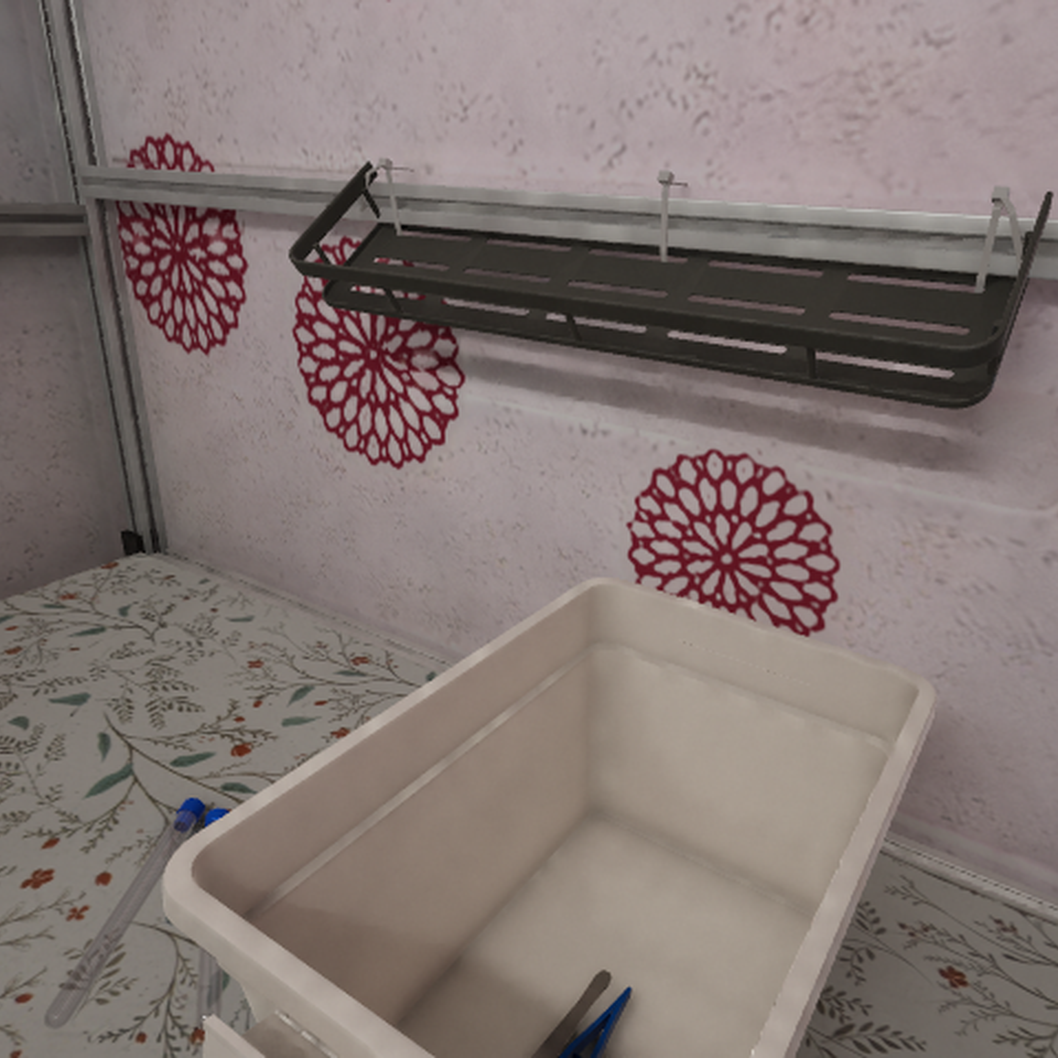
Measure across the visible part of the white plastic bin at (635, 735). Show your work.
Physical size ≈ 28.0 cm
Edge pixels: (222, 817), (892, 817)
Size in pixels = 892 − 222 = 670 px
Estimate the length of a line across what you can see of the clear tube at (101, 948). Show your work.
Physical size ≈ 14.5 cm
Edge pixels: (48, 1029), (192, 813)
Size in pixels = √((192 − 48)² + (1029 − 813)²) = 260 px
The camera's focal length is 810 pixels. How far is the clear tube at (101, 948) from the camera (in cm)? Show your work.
Distance = focal length × physical size / size in pixels = 810 × 14.5 / 260 = 45.2 cm
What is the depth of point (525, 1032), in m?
0.431
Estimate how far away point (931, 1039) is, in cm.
44.2
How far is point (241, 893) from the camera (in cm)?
33.6
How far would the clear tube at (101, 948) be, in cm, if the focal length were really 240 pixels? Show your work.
Distance = focal length × physical size / size in pixels = 240 × 14.5 / 260 = 13.4 cm
